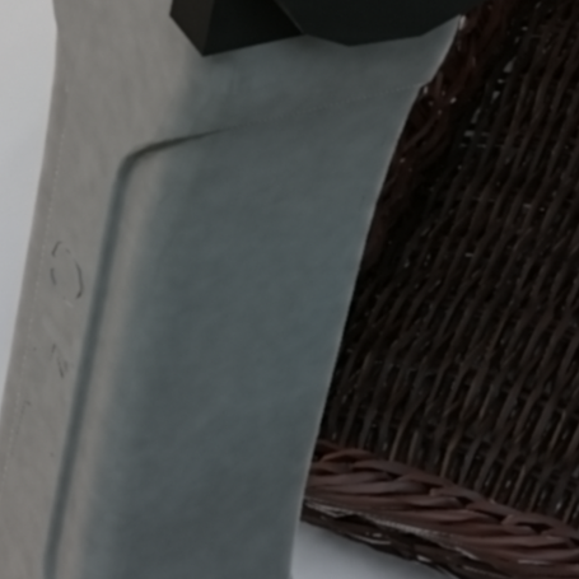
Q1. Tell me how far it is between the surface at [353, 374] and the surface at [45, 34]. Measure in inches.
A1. 7.2 inches

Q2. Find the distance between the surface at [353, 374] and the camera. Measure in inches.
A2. 42.6 inches

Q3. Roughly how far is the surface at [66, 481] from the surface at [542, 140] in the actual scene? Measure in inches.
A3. 17.5 inches

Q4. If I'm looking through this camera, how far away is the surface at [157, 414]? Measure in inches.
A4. 26.6 inches

